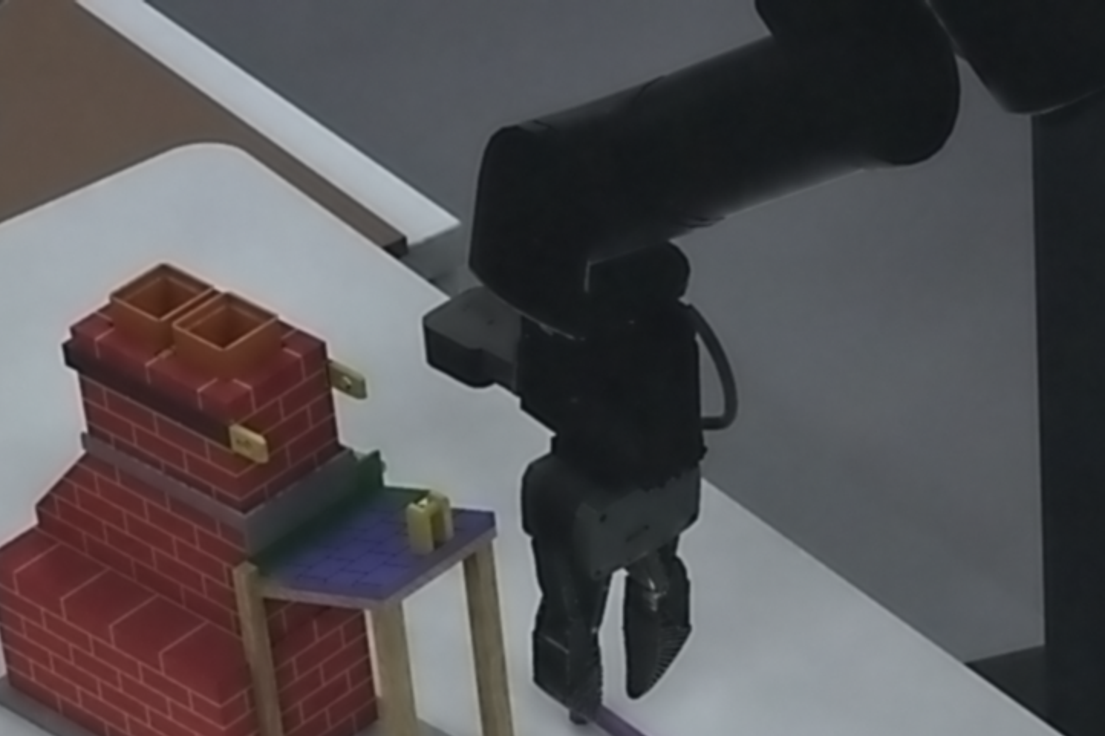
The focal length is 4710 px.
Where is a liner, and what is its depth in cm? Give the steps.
Pixel: (222, 337)
Endpoints: (184, 362), (268, 310)
Size in pixels = sqrt((268 - 184)^2 + (362 - 310)^2) = 99 px
Actual size ≈ 5.2 cm
Depth = focal length * actual size / size in pixels = 4710 * 5.2 / 99 = 247.4 cm
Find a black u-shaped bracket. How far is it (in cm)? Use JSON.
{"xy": [173, 404], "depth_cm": 244.5}
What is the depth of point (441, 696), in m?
2.626
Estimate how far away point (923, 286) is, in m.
4.303
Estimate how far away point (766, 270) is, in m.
4.356
